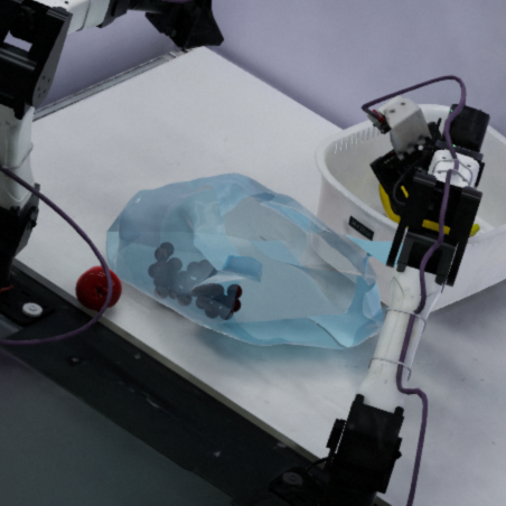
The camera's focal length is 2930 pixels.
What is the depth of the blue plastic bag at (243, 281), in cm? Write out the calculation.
True size ~ 20.2 cm
Opposite edges: (220, 332), (283, 194)
Apparent size = sqrt((283 - 220)**2 + (332 - 194)**2) = 152 px
Distance = focal length * true size / apparent size = 2930 * 20.2 / 152 = 389.4 cm
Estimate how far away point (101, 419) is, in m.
3.729
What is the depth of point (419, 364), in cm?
402.0
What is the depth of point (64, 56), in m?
4.401
